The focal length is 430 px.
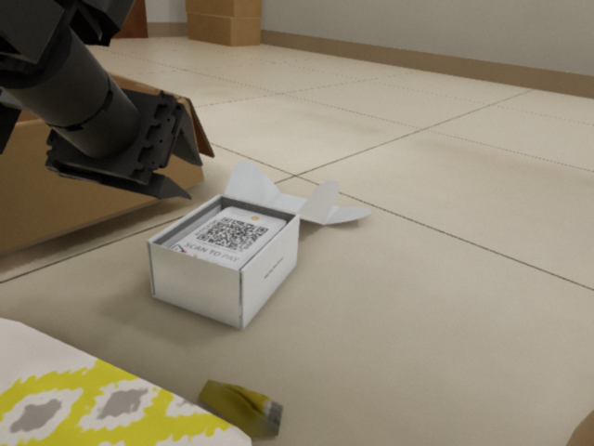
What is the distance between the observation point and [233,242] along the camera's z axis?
52.7 centimetres

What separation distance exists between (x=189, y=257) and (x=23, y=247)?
0.969ft

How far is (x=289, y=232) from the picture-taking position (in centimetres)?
55.6

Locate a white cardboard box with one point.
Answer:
(223, 283)

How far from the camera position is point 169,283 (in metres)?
0.510

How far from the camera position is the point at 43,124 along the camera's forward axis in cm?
56.8

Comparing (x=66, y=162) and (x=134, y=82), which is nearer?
(x=66, y=162)

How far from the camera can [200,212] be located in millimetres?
576

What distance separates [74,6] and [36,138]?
1.182ft

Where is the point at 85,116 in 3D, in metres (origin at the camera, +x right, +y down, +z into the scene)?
(-0.145, -0.073, 0.297)

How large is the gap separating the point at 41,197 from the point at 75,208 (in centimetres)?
4.5

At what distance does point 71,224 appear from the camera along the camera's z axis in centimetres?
59.5

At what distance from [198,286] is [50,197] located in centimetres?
25.4

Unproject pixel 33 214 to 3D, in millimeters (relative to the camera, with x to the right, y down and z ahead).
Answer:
(-340, -11, 560)

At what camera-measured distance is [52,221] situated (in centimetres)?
57.6

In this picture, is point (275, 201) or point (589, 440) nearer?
point (589, 440)

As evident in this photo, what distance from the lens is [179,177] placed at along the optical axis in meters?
0.721

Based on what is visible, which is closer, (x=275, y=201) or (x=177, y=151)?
(x=177, y=151)
